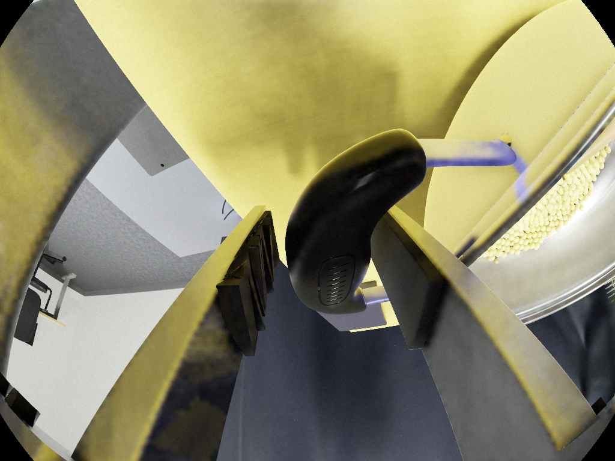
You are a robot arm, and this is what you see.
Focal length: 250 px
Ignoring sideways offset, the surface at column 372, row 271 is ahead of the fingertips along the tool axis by 127 mm.
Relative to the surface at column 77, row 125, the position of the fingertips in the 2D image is lower.
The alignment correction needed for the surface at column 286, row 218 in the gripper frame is 22 mm to the left and 24 mm down.
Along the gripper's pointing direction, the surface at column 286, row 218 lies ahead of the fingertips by 83 mm.
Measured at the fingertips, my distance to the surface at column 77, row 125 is 167 mm.
